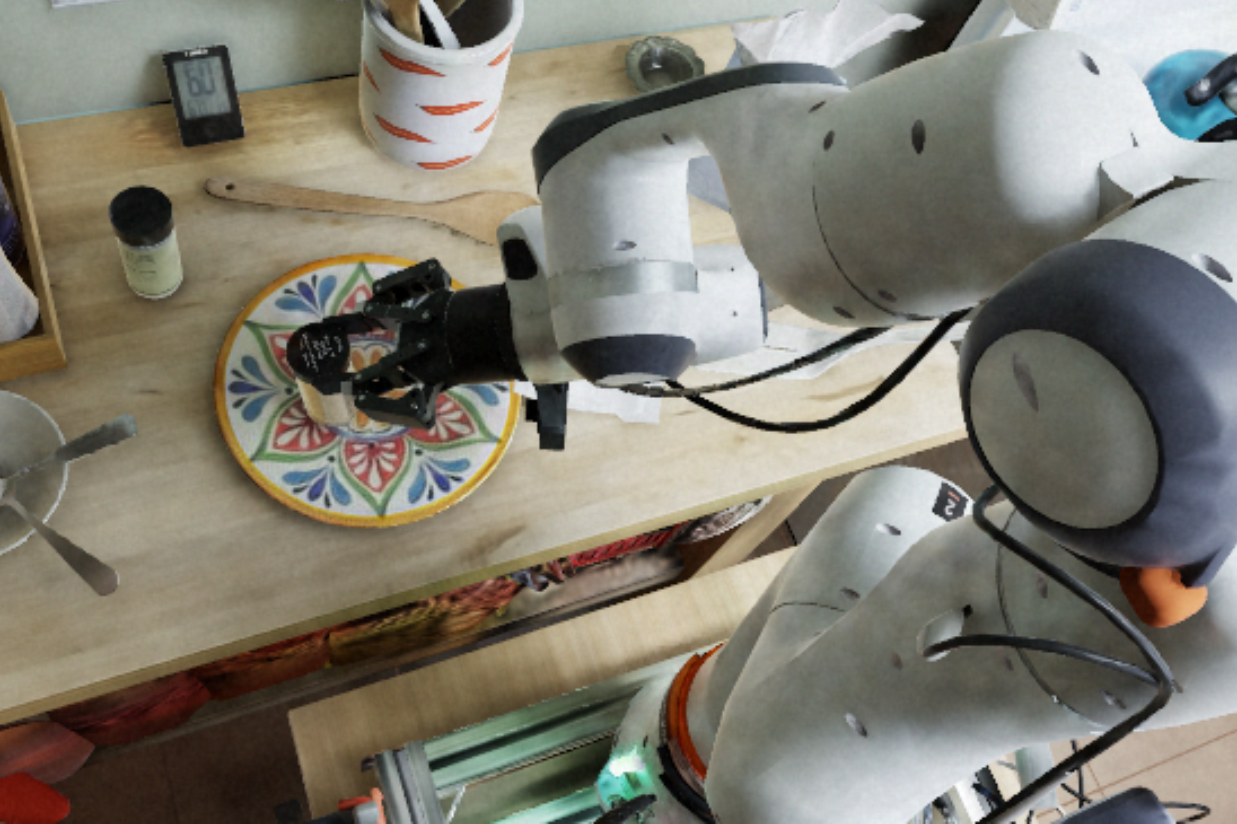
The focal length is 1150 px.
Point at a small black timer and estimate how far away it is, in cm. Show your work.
Position in the image: (208, 116)
Opposite edges: (194, 47), (213, 141)
Size in the image = √((213 - 194)² + (141 - 47)²) = 96 px
Actual size ≈ 8.8 cm
Depth = focal length × actual size / size in the image = 1150 × 8.8 / 96 = 105.4 cm
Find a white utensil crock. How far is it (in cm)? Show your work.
Position in the image: (450, 95)
Opposite edges: (361, 69), (505, 69)
Size in the image = 505 - 361 = 144 px
Actual size ≈ 13.5 cm
Depth = focal length × actual size / size in the image = 1150 × 13.5 / 144 = 107.8 cm
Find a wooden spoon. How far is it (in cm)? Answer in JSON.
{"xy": [463, 213], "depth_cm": 112.8}
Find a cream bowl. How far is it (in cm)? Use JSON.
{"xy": [7, 421], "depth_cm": 92.4}
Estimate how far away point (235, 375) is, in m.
0.995
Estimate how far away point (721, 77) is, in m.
0.592
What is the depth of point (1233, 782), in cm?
202.5
